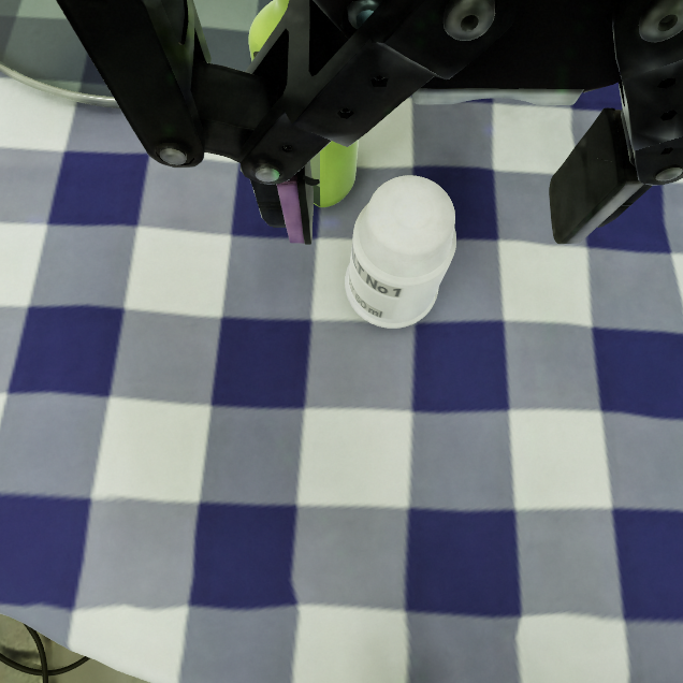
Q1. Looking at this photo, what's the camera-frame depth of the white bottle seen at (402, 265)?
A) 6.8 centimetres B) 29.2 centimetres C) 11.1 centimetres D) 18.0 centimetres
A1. D)

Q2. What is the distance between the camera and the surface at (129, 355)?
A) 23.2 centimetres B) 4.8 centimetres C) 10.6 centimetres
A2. A)

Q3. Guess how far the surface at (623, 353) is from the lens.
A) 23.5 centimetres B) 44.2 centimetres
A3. A)

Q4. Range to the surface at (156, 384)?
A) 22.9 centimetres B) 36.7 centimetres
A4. A)

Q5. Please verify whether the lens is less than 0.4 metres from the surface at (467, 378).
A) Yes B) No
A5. A)

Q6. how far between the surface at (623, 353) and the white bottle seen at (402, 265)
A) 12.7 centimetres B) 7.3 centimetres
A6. A)

